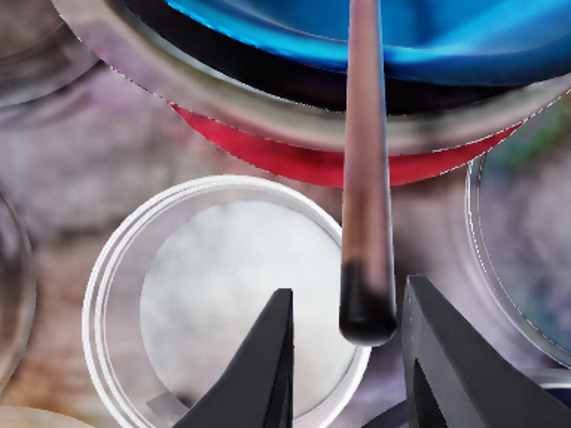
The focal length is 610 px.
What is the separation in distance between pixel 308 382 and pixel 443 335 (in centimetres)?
14.3

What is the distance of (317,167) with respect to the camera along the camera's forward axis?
252mm

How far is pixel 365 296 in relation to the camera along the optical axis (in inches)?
4.39

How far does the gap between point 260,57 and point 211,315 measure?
0.09 meters

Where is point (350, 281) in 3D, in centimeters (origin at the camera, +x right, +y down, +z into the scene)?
(1.2, 1.3, 11.5)

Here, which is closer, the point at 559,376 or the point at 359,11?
the point at 359,11

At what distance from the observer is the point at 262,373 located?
0.08 m

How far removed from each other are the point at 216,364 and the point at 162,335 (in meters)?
0.02

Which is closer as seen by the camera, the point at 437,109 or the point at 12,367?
the point at 437,109

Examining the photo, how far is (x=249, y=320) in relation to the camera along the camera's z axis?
221 mm

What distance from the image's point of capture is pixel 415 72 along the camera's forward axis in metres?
0.17

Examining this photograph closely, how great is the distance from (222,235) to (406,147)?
0.07 metres

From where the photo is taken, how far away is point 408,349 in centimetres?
10.7

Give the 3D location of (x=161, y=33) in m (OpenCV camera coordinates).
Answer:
(-0.038, -0.055, 0.190)

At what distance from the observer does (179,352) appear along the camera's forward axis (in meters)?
0.23

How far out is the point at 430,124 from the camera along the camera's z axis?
7.76 inches

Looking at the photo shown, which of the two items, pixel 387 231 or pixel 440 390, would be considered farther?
pixel 387 231

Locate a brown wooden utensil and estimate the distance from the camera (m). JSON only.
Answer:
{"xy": [372, 226], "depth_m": 0.122}
